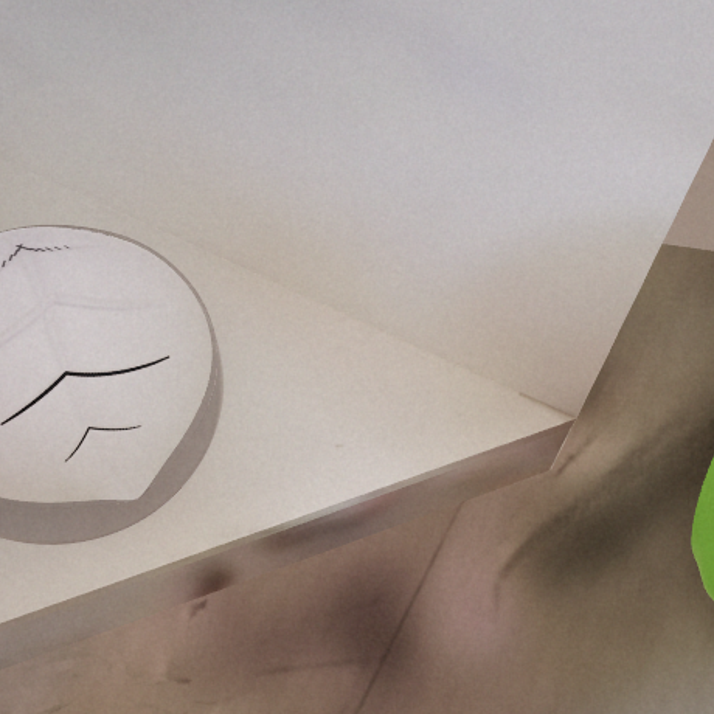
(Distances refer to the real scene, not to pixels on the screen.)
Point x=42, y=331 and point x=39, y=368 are 2.3 cm apart.
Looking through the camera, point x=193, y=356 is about 85.0 cm away.
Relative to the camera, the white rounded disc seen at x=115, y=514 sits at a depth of 83.8 cm.
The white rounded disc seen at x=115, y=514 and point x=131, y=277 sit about 15.0 cm from each other.
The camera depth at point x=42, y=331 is 79.8 cm.
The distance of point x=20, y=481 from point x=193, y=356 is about 13.2 cm.
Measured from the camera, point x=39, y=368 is 79.4 cm away.
